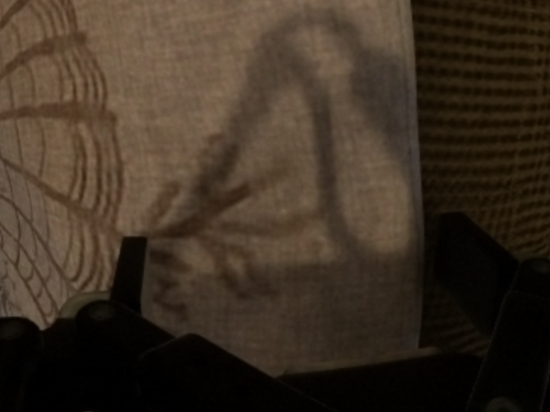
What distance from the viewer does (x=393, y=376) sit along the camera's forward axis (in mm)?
94

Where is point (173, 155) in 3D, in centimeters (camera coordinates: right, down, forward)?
(-2.9, -1.4, 15.7)

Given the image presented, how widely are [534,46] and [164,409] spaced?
18.7 cm

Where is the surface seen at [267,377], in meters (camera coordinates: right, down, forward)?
(-0.001, 0.027, 0.085)

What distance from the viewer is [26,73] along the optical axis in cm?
18.0

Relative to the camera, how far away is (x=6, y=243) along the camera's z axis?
0.769 ft

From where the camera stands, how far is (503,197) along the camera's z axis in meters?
0.214

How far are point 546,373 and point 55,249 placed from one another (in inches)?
6.43

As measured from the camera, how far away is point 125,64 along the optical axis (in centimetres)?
15.7

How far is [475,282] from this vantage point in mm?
144

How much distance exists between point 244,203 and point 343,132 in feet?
0.109

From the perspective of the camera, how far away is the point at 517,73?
199 mm

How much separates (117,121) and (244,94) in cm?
4.3

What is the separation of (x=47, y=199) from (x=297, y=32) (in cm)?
10.5

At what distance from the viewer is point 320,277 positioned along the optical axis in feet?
0.509

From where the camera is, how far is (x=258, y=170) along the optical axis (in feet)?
0.495

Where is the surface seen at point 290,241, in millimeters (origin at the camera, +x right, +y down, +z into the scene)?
(4, 10, 154)
